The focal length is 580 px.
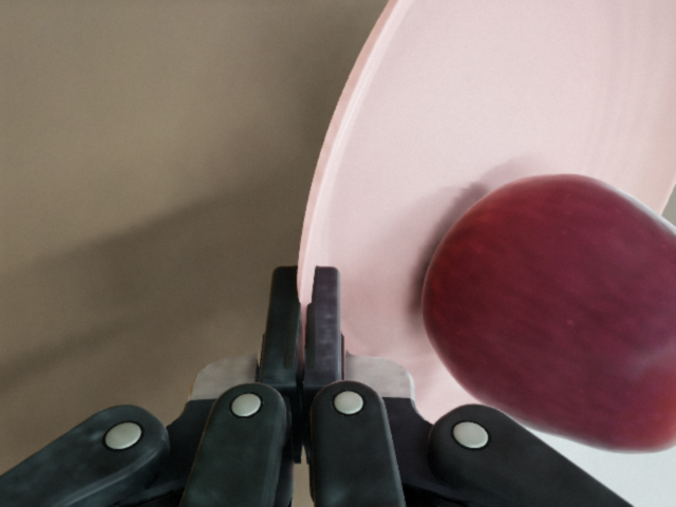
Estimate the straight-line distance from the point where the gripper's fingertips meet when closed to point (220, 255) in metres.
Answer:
0.112

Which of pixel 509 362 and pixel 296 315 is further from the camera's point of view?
pixel 509 362

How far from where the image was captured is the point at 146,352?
23.5cm

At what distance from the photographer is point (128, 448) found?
0.083 meters

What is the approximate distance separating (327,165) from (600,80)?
0.158 meters

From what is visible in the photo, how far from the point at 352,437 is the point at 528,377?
0.082 metres

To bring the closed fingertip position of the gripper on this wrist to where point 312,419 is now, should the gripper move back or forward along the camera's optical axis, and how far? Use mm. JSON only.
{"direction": "back", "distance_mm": 46}

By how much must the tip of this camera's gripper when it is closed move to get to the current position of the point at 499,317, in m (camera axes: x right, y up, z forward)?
(0.049, -0.006, 0.021)

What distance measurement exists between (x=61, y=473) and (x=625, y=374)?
0.121 meters

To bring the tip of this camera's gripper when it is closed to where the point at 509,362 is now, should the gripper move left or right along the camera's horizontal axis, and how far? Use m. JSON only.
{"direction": "right", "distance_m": 0.051}

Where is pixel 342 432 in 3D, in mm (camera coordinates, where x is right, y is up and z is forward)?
(1, -26, 85)

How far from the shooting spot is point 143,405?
0.809ft

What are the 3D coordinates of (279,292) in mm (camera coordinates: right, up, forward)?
(-12, -8, 118)

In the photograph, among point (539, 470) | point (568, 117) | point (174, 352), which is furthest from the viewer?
point (174, 352)

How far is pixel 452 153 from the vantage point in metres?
0.174

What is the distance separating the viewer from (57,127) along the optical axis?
175 millimetres

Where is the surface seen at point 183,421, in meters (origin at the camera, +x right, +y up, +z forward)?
(-0.025, -0.027, 0.094)

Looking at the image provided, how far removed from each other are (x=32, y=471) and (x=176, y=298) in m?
0.155

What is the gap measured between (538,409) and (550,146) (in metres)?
0.103

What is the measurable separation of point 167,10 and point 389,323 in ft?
0.395

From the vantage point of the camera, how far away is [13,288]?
188mm

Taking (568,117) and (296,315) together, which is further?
(568,117)

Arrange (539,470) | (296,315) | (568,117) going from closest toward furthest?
(539,470) → (296,315) → (568,117)

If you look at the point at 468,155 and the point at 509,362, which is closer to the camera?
the point at 509,362

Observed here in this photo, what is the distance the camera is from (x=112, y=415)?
0.088 meters

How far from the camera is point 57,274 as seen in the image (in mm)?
196

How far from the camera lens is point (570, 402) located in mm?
146
